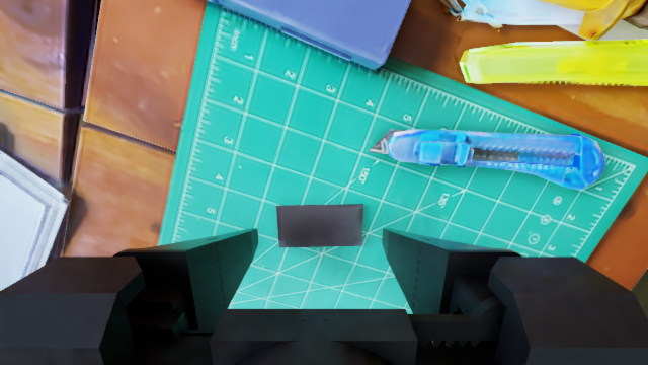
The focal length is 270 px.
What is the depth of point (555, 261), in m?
0.089
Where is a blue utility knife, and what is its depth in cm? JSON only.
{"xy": [580, 160], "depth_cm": 16.8}
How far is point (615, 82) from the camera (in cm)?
15.9
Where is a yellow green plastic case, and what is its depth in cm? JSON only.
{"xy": [617, 64], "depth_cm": 15.4}
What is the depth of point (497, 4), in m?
0.150
